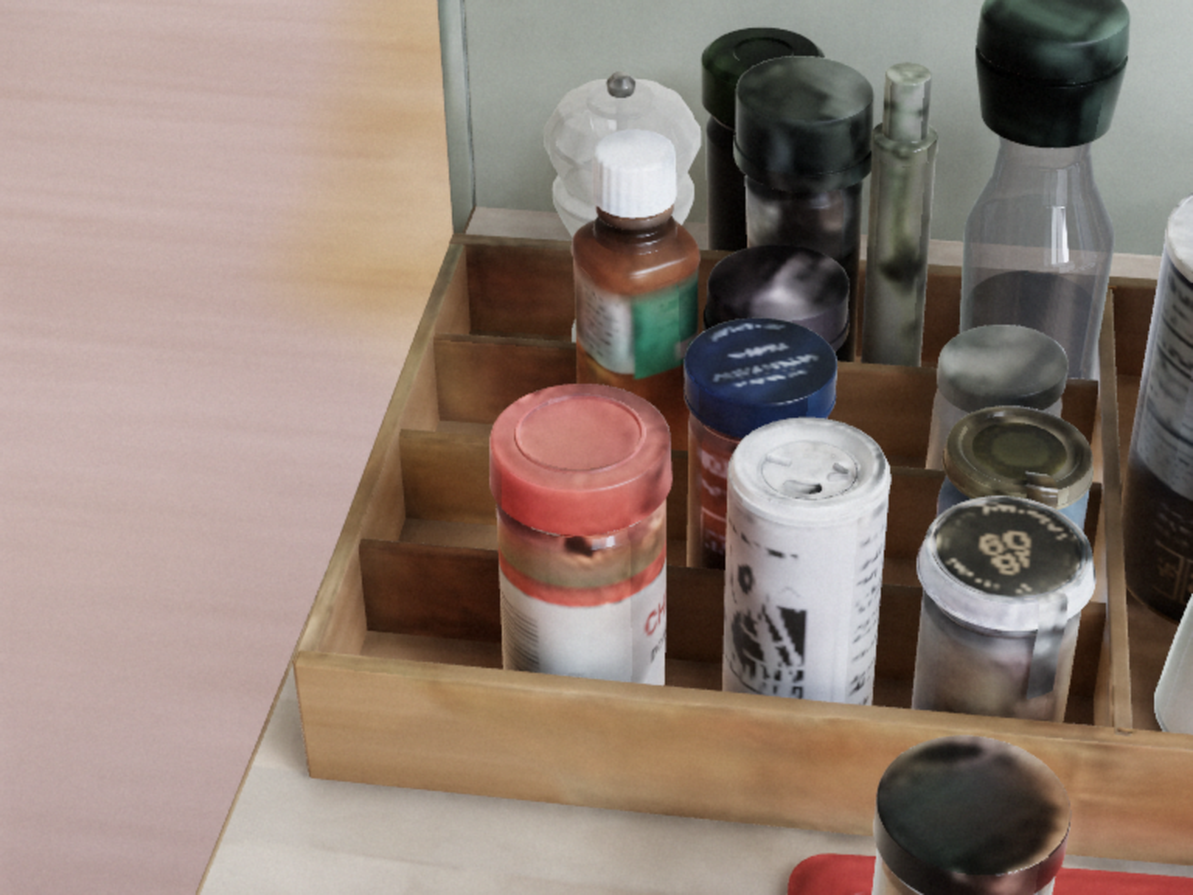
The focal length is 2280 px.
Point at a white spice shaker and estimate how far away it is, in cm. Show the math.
Location: (838, 511)
Edge pixels: (725, 552), (881, 564)
Span in the image = √((881 − 725)² + (564 − 552)²) = 156 px
True span ≈ 4.8 cm
Distance = focal length × true span / span in the image = 2280 × 4.8 / 156 = 70.2 cm
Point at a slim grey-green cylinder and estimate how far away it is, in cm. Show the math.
Location: (909, 227)
Edge pixels: (868, 212), (931, 215)
Span in the image = √((931 − 868)² + (215 − 212)²) = 63 px
True span ≈ 2.3 cm
Distance = focal length × true span / span in the image = 2280 × 2.3 / 63 = 83.2 cm
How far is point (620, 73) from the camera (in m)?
0.837
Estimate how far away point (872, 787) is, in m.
0.720
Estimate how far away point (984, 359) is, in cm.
81.5
